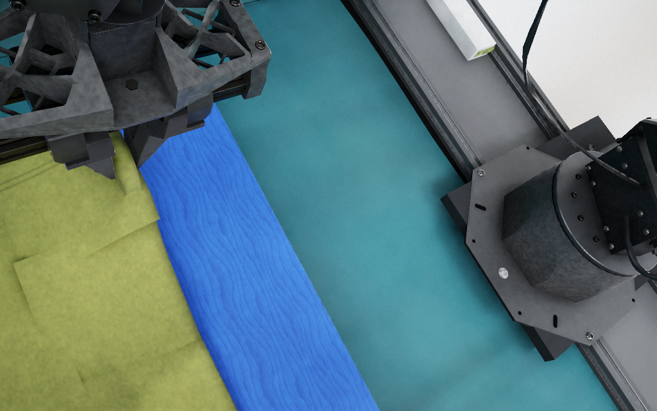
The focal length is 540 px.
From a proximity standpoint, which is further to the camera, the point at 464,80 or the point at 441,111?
the point at 464,80

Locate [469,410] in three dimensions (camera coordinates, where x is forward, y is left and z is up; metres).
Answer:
(0.483, -0.126, -0.184)

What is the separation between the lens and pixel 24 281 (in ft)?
1.07

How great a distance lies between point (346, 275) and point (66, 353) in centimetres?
24.7

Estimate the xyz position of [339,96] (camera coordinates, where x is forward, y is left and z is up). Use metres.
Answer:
(0.577, -0.012, 0.117)

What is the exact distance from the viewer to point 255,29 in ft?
0.93

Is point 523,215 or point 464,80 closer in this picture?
point 523,215

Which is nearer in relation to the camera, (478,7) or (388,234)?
(388,234)

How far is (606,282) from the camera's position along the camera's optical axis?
0.48 m

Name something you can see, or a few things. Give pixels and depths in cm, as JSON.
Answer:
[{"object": "white carton", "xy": [473, 38], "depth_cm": 65.5}]

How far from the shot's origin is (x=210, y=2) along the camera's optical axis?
27.2cm

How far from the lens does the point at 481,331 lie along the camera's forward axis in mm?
521

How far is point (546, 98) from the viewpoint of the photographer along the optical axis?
661 mm

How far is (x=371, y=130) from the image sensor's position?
57.3 centimetres

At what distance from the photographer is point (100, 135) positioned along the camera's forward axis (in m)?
0.25

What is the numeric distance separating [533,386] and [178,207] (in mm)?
372

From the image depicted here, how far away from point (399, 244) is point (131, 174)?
0.28m

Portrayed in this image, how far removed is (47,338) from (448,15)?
565 millimetres
